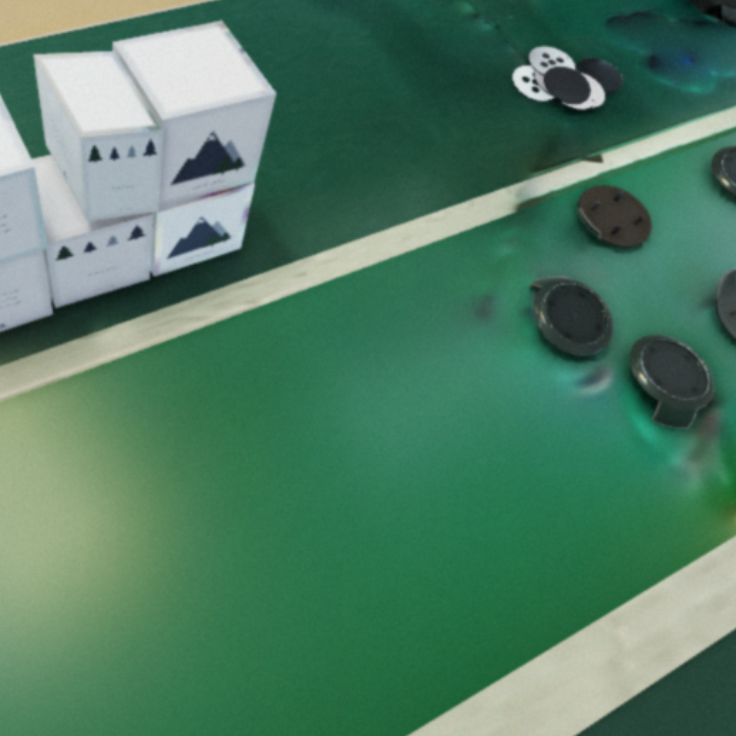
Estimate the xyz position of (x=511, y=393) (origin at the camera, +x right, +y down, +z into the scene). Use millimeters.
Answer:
(139, 22, 801)

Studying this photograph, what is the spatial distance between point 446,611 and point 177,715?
9.33 inches

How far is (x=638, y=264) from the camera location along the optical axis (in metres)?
0.916

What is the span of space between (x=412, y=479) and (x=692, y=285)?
1.385 feet

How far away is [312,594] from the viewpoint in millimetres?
668

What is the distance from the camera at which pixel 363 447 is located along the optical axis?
73.5cm

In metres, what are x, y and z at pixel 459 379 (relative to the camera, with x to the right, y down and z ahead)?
(0.087, 0.008, 0.792)

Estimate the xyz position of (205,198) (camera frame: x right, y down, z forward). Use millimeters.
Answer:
(-149, -156, 677)

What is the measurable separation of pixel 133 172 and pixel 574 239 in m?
0.529

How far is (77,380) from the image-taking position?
686 mm

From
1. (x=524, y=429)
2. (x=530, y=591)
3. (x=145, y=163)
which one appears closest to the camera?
(x=145, y=163)

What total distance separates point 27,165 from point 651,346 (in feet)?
2.104

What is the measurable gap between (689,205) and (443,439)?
1.526 feet

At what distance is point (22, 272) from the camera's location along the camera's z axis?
628mm

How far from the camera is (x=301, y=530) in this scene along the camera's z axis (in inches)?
27.06

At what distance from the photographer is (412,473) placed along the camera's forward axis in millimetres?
737

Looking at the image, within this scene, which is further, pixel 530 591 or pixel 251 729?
pixel 530 591

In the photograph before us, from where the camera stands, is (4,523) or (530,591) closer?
(4,523)

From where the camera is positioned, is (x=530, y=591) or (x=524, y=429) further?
(x=524, y=429)

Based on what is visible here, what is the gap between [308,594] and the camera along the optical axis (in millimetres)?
667

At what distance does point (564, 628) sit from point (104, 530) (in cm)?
40.2

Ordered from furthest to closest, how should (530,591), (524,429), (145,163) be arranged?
1. (524,429)
2. (530,591)
3. (145,163)

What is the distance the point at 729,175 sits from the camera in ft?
3.256
